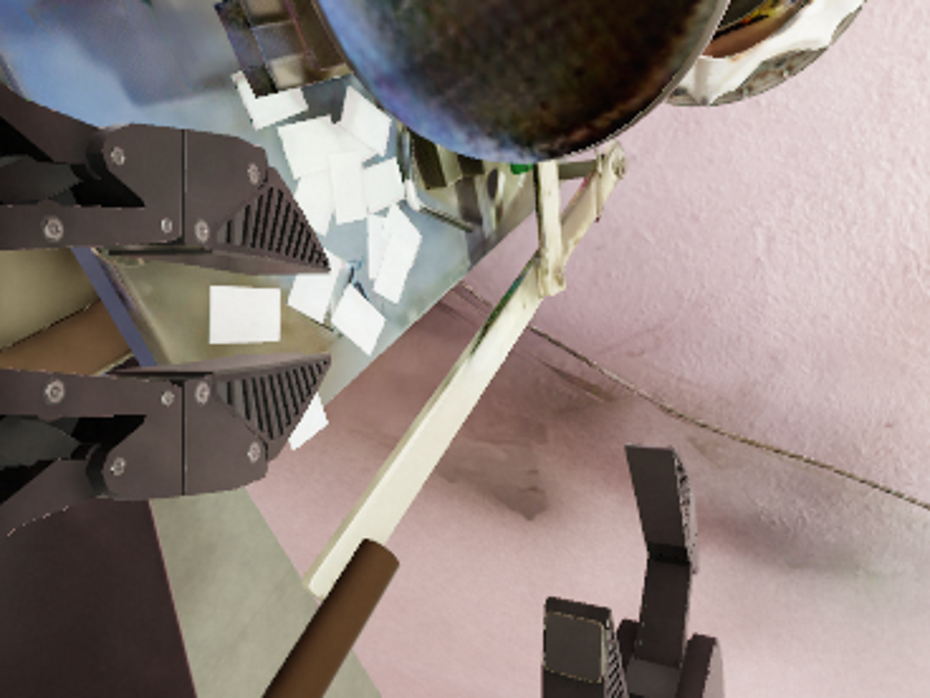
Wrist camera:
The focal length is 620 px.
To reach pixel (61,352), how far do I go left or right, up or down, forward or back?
10.4 centimeters to the left, 1.5 centimeters down and 3.0 centimeters forward

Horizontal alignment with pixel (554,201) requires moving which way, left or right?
Right

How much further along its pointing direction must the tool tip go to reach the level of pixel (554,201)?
Approx. 12.2 centimeters

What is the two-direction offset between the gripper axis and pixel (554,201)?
8.3 centimeters to the right and 5.9 centimeters up

